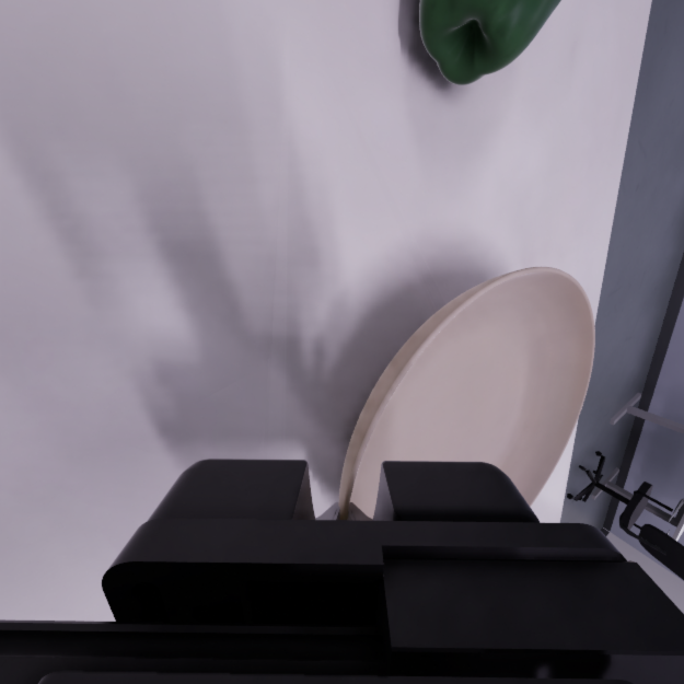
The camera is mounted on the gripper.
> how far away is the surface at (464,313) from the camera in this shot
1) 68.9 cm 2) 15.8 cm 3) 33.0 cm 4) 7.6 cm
2
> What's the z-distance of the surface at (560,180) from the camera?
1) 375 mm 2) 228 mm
2
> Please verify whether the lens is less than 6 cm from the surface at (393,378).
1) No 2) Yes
1
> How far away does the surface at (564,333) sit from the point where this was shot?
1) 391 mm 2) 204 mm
2
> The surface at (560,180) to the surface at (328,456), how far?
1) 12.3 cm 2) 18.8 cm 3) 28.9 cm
3
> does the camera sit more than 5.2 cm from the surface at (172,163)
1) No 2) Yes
2
